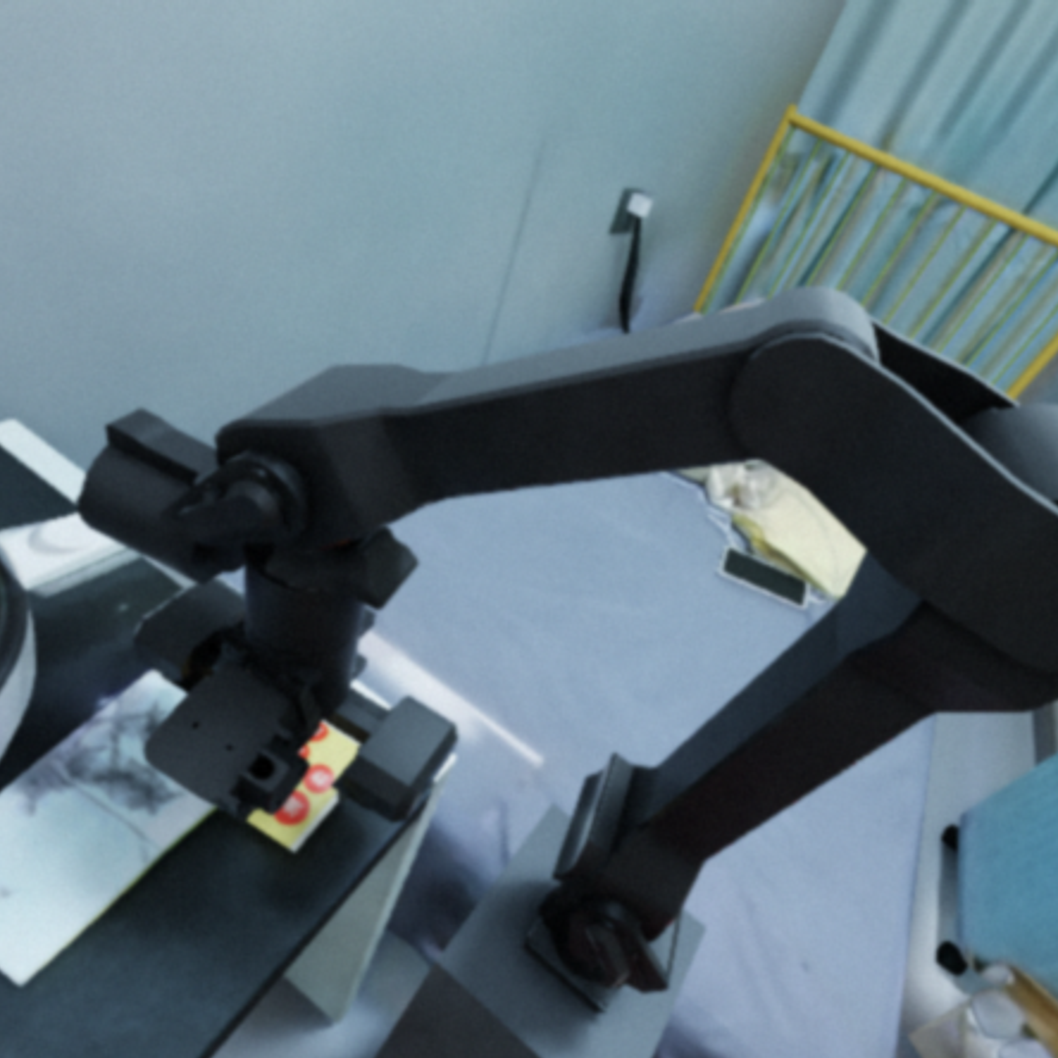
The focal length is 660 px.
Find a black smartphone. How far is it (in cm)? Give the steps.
Position in the image: (768, 575)
Edge pixels: (719, 560), (807, 596)
Span in pixels = sqrt((807 - 719)^2 + (596 - 560)^2) = 95 px
Physical span ≈ 17.4 cm
Depth = focal length * physical span / span in pixels = 660 * 17.4 / 95 = 120.9 cm
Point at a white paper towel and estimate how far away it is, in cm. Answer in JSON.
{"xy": [77, 818], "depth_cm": 39.9}
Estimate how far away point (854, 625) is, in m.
0.223
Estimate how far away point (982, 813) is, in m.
1.470
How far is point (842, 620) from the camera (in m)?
0.236
